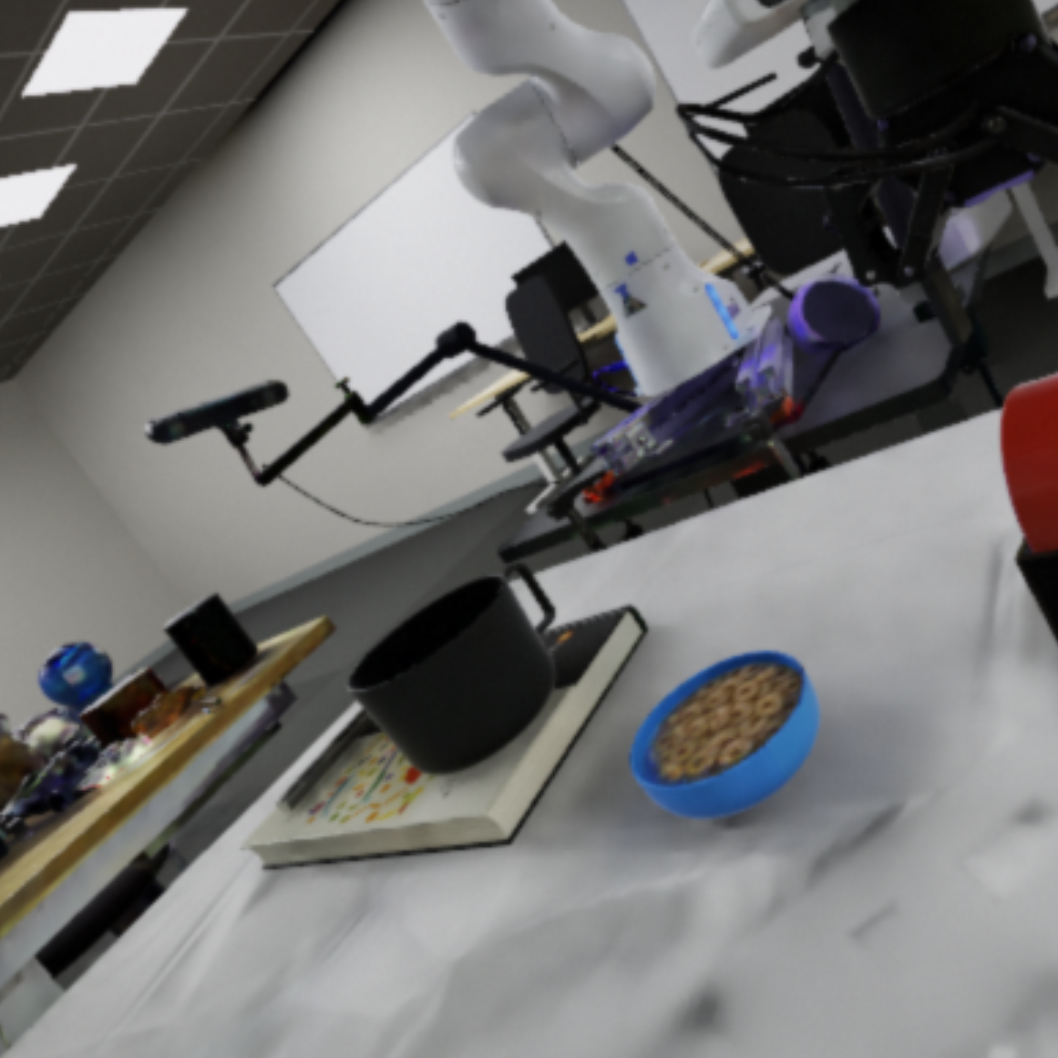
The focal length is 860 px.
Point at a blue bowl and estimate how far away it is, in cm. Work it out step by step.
Position in the image: (703, 728)
Edge pixels: (647, 792), (811, 683)
Span in pixels = sqrt((811 - 647)^2 + (792 - 683)^2) = 197 px
Real span: about 9.4 cm
Depth = focal length * real span / span in pixels = 860 * 9.4 / 197 = 41.0 cm
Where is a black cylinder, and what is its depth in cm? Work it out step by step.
Position in the image: (198, 638)
Edge pixels: (188, 609), (236, 672)
Span in pixels = sqrt((236 - 188)^2 + (672 - 609)^2) = 79 px
Real span: about 10.0 cm
Depth = focal length * real span / span in pixels = 860 * 10.0 / 79 = 108.9 cm
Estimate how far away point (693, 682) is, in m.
0.477
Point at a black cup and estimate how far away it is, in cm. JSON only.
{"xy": [490, 652], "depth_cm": 53.8}
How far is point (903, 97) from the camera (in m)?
0.354
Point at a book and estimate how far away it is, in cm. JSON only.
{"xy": [329, 821], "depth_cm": 60.3}
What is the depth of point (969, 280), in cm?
101.6
